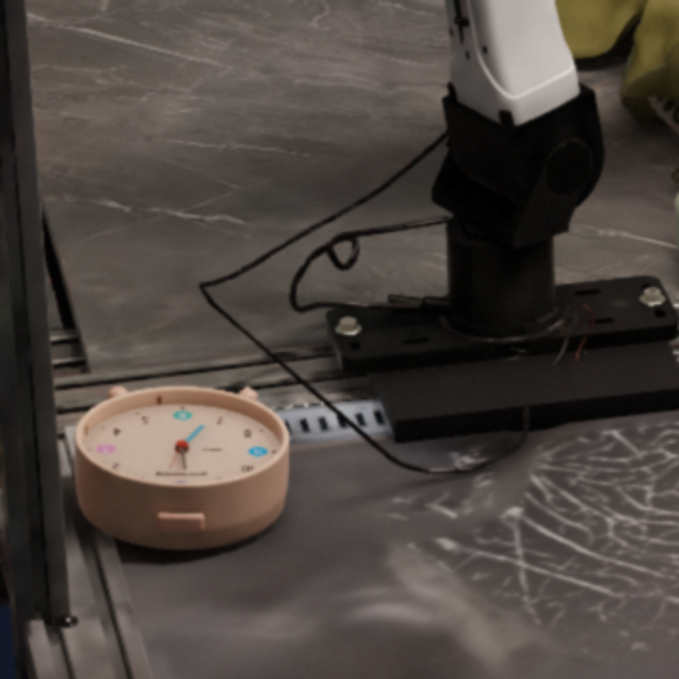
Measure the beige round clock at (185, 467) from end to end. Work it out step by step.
Real size: about 11.8 cm
Edges: (74, 467), (288, 467)
Apparent size = 288 - 74 = 214 px
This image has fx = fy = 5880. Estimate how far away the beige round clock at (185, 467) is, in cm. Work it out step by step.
Depth = focal length * real size / apparent size = 5880 * 11.8 / 214 = 324.2 cm
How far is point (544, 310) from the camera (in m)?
3.410
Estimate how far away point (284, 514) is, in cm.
327.6
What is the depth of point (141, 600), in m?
3.194
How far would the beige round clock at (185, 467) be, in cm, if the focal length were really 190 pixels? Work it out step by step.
Depth = focal length * real size / apparent size = 190 * 11.8 / 214 = 10.5 cm
